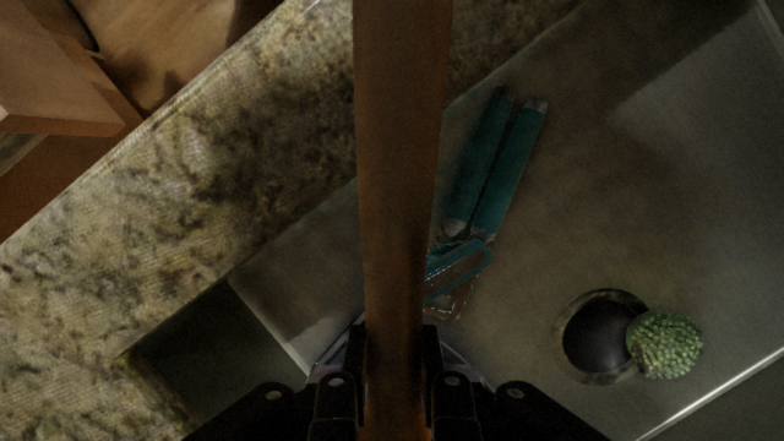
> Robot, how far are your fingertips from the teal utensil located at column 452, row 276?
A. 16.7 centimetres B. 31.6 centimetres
A.
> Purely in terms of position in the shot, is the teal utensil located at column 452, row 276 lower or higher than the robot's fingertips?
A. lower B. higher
B.
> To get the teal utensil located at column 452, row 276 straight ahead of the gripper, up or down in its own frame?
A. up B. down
B.
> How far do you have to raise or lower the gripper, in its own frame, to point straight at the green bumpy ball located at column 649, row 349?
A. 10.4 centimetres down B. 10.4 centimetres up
A.
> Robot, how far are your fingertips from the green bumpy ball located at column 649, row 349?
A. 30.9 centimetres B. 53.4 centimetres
A.
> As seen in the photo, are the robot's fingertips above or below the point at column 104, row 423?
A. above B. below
A.
